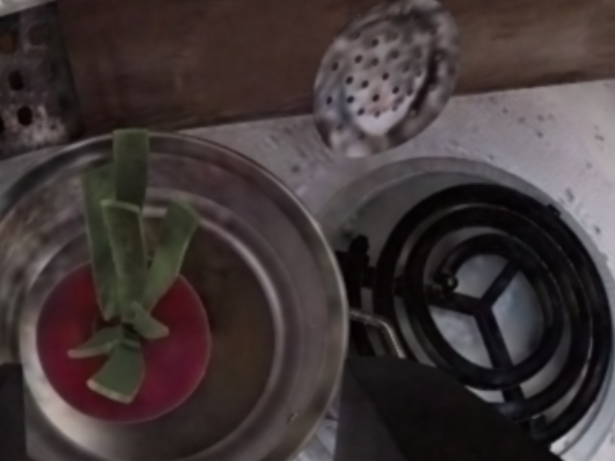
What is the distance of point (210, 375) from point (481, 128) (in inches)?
6.55

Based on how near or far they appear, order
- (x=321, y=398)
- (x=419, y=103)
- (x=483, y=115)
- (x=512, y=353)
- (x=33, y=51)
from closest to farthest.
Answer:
(x=33, y=51) → (x=321, y=398) → (x=419, y=103) → (x=512, y=353) → (x=483, y=115)

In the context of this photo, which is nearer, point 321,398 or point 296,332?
point 321,398

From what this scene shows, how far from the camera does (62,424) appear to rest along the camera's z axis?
144mm

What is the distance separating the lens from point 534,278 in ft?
0.643

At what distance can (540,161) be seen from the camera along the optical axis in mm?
251

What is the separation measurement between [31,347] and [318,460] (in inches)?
3.56

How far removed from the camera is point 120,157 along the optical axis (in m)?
0.106

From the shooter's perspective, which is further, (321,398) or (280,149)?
(280,149)

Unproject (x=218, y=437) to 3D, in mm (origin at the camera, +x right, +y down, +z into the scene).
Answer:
(-23, 58, 154)

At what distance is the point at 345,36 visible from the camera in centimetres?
13.0

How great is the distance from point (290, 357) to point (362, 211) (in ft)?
0.216

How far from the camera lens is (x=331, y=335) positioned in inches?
5.67

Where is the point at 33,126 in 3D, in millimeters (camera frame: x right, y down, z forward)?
(-66, -24, 127)

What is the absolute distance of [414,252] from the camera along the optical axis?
0.190m

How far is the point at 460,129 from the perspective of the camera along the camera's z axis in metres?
0.251

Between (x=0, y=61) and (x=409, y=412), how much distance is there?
0.363 feet
